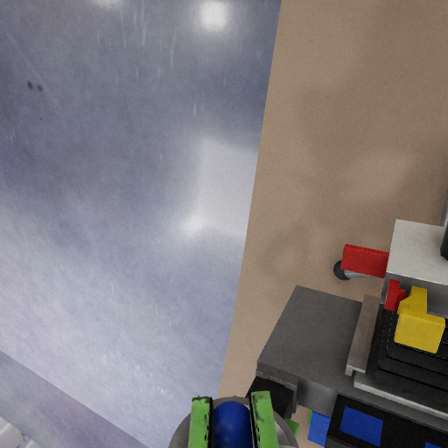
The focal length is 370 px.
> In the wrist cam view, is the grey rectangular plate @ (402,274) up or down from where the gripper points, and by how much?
0.055 metres up
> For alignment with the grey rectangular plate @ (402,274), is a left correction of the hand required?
no
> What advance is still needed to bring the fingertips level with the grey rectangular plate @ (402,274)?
roughly 0.018 metres
